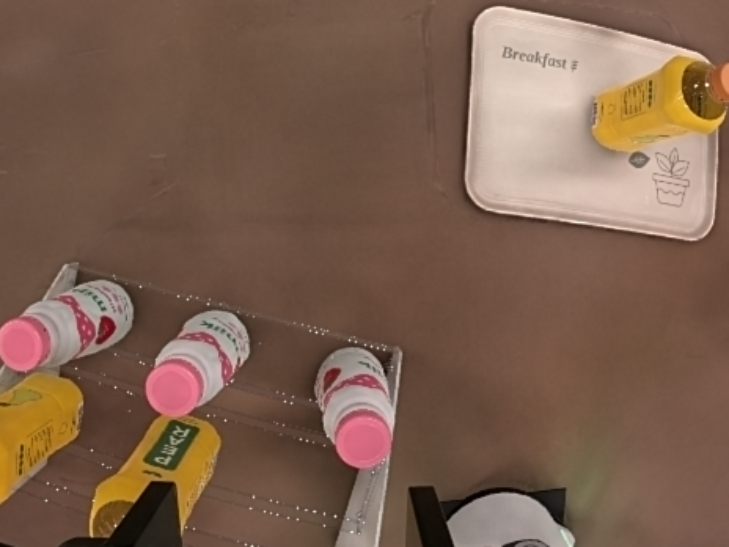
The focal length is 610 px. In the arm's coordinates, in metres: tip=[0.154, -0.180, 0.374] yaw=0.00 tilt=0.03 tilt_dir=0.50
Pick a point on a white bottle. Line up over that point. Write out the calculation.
White bottle: at (79, 318)
Spot straight below the gripper: (313, 308)
Offset right in the image: about -0.192 m
Offset up in the image: about 0.011 m
Image right, in the arm's axes = (cos(yaw), sin(yaw)) = (cos(0.00), sin(0.00)) = (1.000, 0.000)
Image up, in the arm's axes = (-sin(yaw), cos(yaw)) = (0.000, 1.000)
Move = offset right * image right + offset up * image up = -0.192 * (1.000, 0.000) + 0.011 * (0.000, 1.000) = (-0.192, 0.011) m
Goal = tip + move = (0.154, -0.180) + (-0.192, 0.011) = (-0.038, -0.169) m
Distance to move = sqrt((-0.192)^2 + 0.011^2) = 0.192 m
Already lined up (within 0.02 m)? 0.192 >= 0.02, so no
